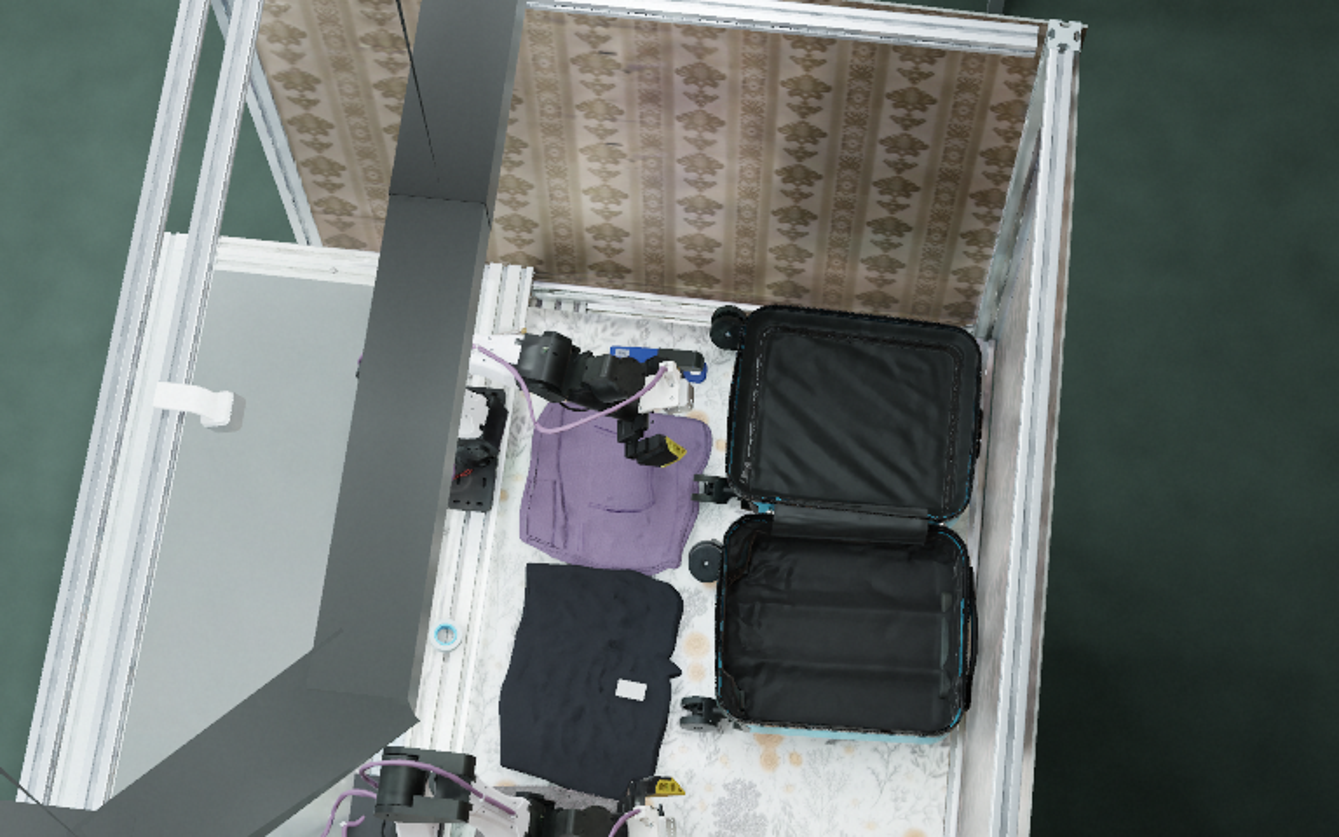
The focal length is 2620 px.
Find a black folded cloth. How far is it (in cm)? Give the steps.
Pixel: (614, 721)
Edges: (568, 789), (614, 568)
Apparent size = √((614 - 568)² + (789 - 568)²) = 226 px
Real size ≈ 34.2 cm
Depth = focal length × real size / apparent size = 2620 × 34.2 / 226 = 396.5 cm
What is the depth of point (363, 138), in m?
3.80
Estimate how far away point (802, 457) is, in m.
3.94
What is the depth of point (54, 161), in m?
5.10
